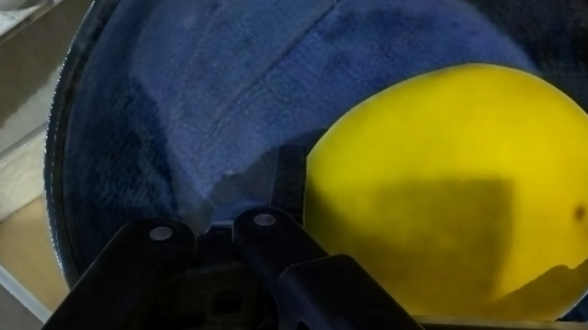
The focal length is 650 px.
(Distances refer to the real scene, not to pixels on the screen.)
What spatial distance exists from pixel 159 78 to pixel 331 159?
75 mm

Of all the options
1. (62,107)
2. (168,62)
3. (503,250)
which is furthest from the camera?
(168,62)

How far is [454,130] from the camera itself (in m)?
0.120

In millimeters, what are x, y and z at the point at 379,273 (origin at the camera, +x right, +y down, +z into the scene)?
(17, 22, 129)

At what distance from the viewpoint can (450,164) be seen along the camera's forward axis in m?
0.118

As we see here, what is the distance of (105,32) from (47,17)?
1.790ft

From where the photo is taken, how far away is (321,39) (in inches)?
7.91

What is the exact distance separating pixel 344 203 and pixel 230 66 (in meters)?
0.085

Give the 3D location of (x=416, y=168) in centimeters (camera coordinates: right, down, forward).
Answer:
(2.3, 0.1, 12.1)

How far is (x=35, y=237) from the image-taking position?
250mm

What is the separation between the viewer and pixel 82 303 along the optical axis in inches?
3.83

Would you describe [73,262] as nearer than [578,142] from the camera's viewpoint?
No

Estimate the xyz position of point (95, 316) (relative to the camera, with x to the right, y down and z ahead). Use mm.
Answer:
(-29, 22, 95)

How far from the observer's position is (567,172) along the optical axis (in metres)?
0.119

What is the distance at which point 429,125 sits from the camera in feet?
0.402

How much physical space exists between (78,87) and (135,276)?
0.210ft

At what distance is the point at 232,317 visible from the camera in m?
0.121

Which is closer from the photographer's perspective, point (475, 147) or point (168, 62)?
point (475, 147)

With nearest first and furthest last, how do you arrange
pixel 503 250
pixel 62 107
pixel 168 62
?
1. pixel 503 250
2. pixel 62 107
3. pixel 168 62

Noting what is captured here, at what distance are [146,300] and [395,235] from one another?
1.90 inches

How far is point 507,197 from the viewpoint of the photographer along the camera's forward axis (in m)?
0.116

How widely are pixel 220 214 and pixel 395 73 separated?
0.315 feet
